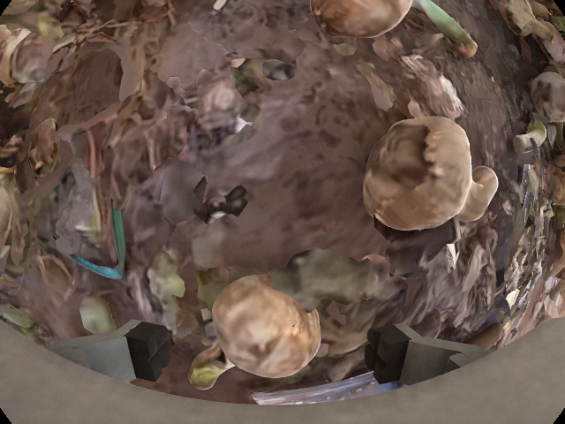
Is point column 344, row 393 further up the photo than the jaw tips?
no
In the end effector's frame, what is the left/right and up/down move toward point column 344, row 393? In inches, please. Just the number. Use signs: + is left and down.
[-2.0, 2.8]
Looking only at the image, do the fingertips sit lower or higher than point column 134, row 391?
higher
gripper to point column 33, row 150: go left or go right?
left
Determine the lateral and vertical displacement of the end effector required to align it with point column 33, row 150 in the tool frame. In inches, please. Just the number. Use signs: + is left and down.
[6.1, -3.6]
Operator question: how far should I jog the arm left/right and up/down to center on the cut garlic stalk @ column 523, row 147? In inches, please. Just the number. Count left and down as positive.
[-7.3, -4.0]
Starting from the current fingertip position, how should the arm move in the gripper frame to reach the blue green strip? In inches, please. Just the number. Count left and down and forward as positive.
[3.3, -1.7, 1.3]
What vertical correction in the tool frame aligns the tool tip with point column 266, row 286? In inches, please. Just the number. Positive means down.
-0.9
